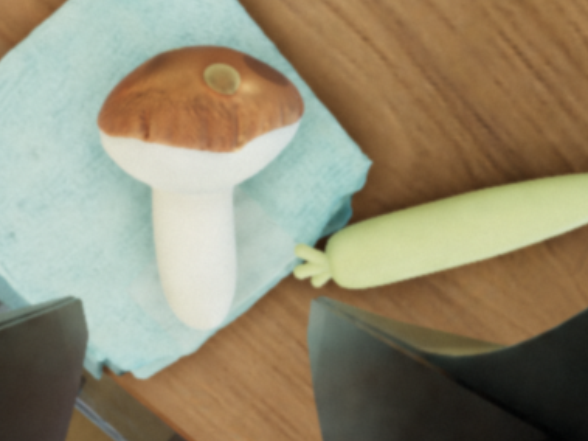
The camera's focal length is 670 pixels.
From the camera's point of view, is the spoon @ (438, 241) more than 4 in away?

Yes.

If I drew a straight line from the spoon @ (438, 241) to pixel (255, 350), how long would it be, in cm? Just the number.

7

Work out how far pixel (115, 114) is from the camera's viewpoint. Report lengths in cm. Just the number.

16

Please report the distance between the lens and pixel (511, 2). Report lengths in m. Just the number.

0.21

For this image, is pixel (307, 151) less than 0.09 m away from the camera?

No.

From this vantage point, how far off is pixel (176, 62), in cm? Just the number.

16

